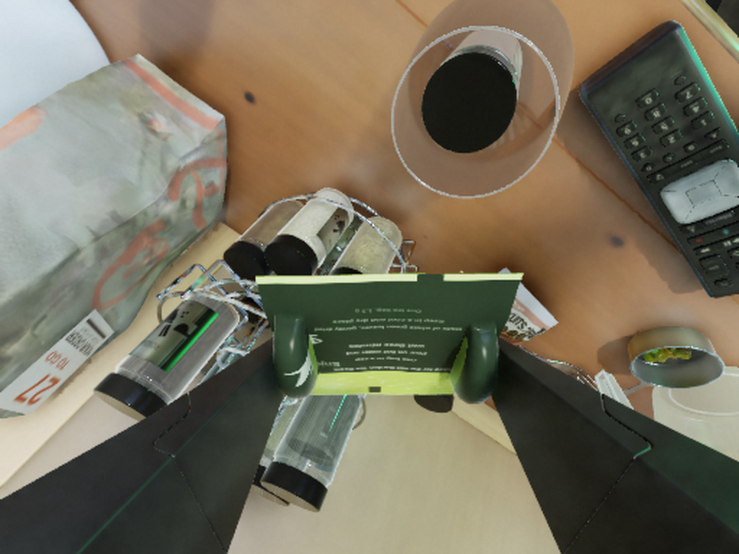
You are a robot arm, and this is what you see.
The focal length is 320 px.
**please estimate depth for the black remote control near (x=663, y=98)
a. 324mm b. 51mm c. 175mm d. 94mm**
c

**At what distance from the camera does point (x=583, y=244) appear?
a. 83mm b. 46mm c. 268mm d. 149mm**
c

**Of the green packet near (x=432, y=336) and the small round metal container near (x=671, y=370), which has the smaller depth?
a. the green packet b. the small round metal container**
a

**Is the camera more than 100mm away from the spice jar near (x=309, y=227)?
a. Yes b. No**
a

